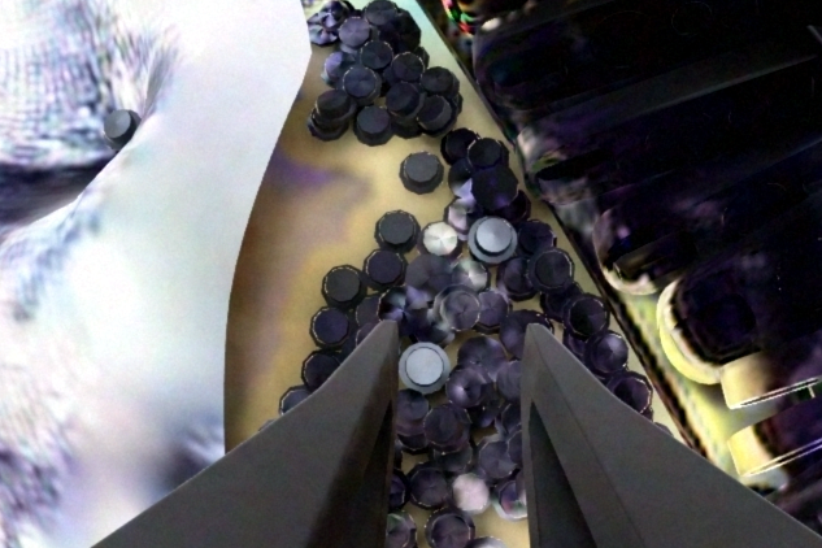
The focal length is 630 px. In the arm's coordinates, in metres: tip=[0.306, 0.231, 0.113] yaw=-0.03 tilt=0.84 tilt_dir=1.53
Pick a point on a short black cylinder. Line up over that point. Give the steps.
Short black cylinder: at (436, 108)
Going straight down, the gripper lands at: (452, 369)
Gap right in the image ≈ -0.006 m
Gap up in the image ≈ 0.071 m
Image right, in the arm's axes = (cos(yaw), sin(yaw)) = (cos(-0.03), sin(-0.03)) = (1.000, -0.030)
Image up, in the arm's axes = (-sin(yaw), cos(yaw)) = (0.030, 1.000)
Move = gap right · image right + gap up · image up = -0.006 · (1.000, -0.030) + 0.071 · (0.030, 1.000) = (-0.004, 0.071) m
Goal = tip + move = (0.306, 0.231) + (-0.004, 0.071) = (0.302, 0.302) m
Length of the move = √((-0.004)² + 0.071²) = 0.071 m
Lined up before the move (within 0.02 m)? 0.071 ≥ 0.02, so no
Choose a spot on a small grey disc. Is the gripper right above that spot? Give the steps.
Small grey disc: at (413, 365)
Going straight down, the gripper lands at: (452, 369)
Gap right in the image ≈ -0.010 m
Gap up in the image ≈ 0.000 m
Image right, in the arm's axes = (cos(yaw), sin(yaw)) = (cos(-0.03), sin(-0.03)) = (1.000, -0.030)
Image up, in the arm's axes = (-sin(yaw), cos(yaw)) = (0.030, 1.000)
Move = gap right · image right + gap up · image up = -0.010 · (1.000, -0.030) + 0.000 · (0.030, 1.000) = (-0.010, 0.000) m
Goal = tip + move = (0.306, 0.231) + (-0.010, 0.000) = (0.296, 0.231) m
Length of the move = √((-0.010)² + 0.000²) = 0.010 m
Lined up (within 0.02 m)? 0.010 < 0.02, so yes
